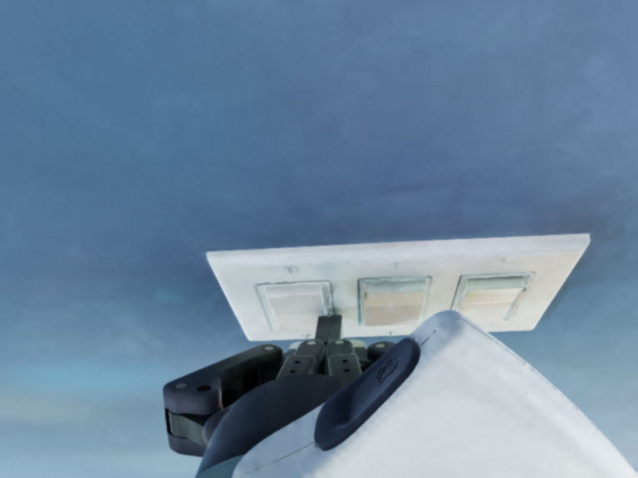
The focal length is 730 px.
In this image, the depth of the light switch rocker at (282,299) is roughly 33.7 centimeters.
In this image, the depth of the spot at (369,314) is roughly 36.8 centimeters.
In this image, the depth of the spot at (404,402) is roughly 15.1 centimeters.
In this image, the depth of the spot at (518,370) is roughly 15.7 centimeters.
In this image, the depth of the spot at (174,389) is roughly 28.6 centimeters.
